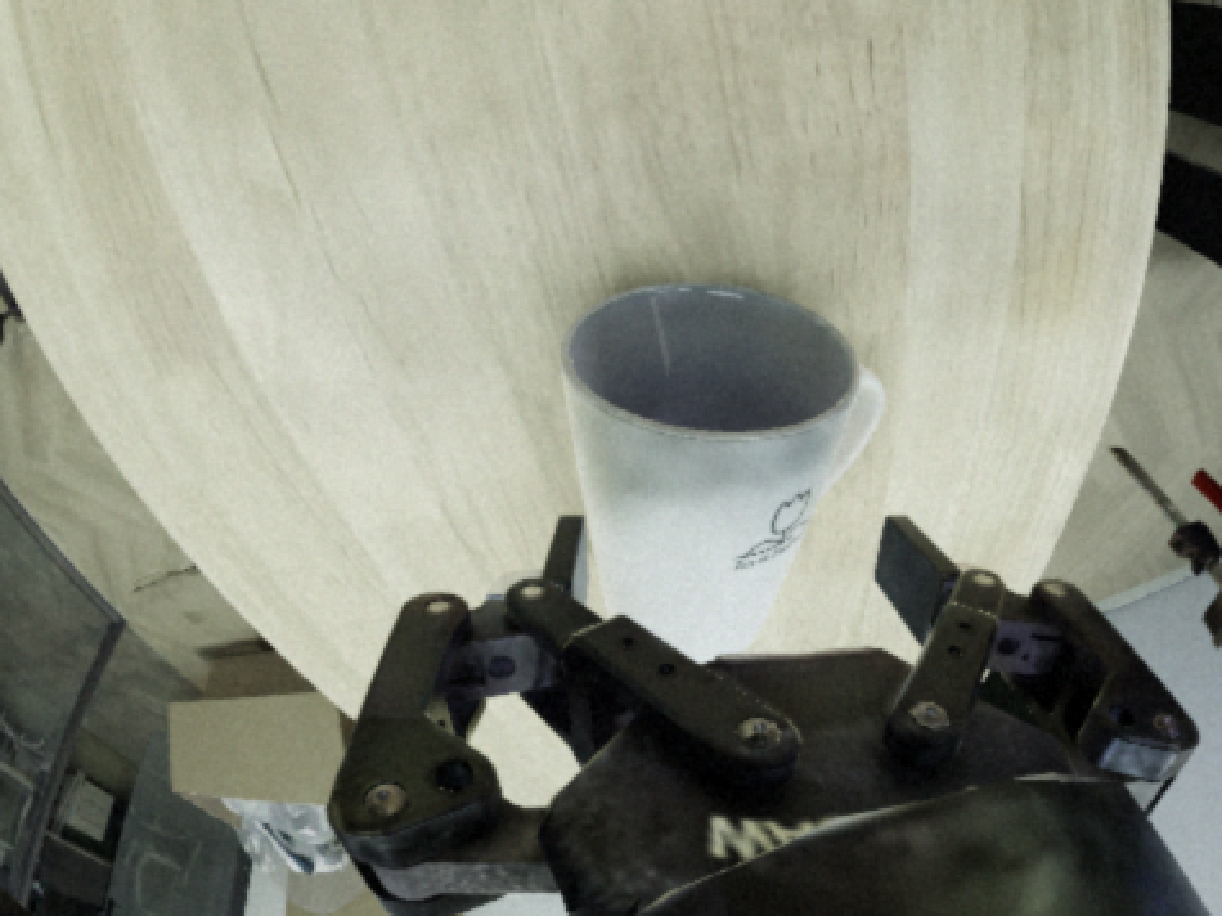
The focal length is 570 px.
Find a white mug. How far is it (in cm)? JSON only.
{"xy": [724, 518], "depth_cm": 14.6}
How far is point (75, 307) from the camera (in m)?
0.151
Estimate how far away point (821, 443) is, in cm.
13.7
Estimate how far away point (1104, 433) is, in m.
1.141
